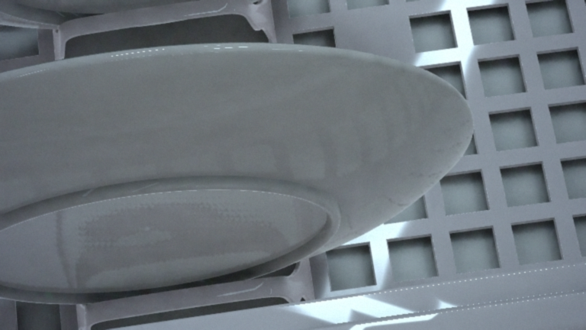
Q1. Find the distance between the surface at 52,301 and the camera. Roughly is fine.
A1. 49 cm

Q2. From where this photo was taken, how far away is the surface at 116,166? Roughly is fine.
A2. 40 cm

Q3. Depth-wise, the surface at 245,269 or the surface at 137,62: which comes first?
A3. the surface at 137,62

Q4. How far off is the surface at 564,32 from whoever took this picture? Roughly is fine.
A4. 58 cm

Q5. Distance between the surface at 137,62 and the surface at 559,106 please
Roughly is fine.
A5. 23 cm

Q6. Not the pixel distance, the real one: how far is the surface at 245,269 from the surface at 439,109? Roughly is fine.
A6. 9 cm

